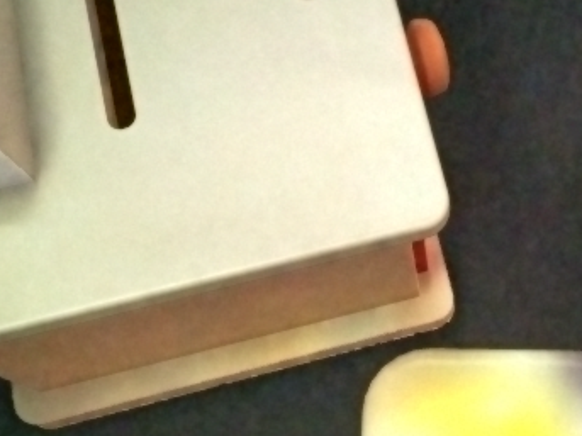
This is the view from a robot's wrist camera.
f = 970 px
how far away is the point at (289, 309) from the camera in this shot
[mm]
317 millimetres.
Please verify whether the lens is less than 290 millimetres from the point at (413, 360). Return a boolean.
True
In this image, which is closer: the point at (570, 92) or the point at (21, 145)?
The point at (21, 145).
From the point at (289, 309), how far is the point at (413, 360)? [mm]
198 millimetres.
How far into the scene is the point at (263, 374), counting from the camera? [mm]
349 millimetres.
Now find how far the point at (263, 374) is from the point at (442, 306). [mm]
67 millimetres.
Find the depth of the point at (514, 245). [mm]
348 millimetres.
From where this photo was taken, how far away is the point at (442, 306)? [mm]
333 millimetres.
